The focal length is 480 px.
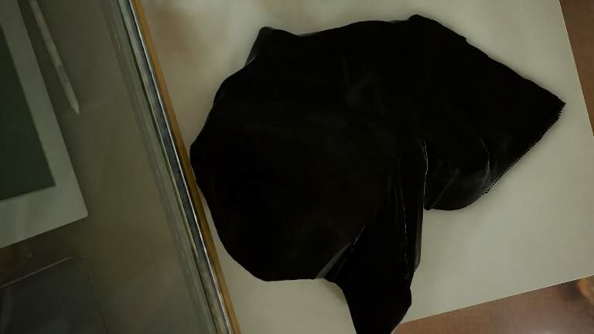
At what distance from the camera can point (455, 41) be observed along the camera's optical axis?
61.3 cm

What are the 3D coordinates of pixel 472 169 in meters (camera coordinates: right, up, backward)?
(0.209, -0.003, -0.568)

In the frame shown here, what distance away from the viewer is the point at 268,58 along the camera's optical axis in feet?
1.926

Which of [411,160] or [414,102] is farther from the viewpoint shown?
[414,102]

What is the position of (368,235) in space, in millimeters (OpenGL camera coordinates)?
(80, -76, -529)

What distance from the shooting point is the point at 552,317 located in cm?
141.9

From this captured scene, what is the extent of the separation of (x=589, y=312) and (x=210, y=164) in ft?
4.460

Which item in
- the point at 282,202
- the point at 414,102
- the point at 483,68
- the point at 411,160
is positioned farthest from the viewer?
the point at 483,68

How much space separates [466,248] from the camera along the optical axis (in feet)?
2.121

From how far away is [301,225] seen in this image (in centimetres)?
51.0

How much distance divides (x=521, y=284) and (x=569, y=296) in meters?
0.943

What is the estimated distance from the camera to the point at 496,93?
61.7 cm

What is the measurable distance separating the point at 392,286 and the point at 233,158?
239mm

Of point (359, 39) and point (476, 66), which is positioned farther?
point (476, 66)

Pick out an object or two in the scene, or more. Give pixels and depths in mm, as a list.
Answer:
- black cloth [299,147]: 526 mm

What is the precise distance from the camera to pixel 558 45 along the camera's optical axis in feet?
2.029

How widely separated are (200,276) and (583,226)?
1.649ft

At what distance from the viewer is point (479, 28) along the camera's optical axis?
2.046 feet
